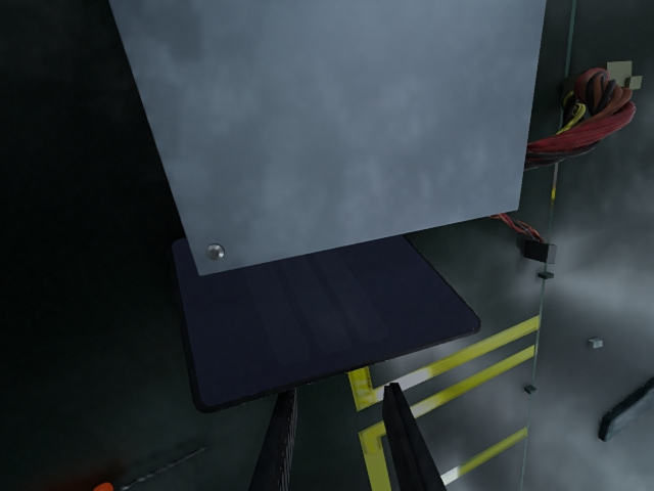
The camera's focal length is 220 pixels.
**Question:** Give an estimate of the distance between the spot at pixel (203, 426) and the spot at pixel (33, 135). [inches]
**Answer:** That's roughly 9.1 inches.

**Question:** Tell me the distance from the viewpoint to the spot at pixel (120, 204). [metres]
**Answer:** It's 0.131 metres away.

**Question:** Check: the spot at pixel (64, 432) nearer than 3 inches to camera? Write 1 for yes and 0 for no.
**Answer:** 0

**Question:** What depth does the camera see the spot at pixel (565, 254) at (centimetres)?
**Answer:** Around 25.9 centimetres.

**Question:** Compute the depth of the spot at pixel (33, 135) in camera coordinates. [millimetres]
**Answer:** That's 114 millimetres.

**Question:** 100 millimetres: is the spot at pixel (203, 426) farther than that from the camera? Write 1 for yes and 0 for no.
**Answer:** 1

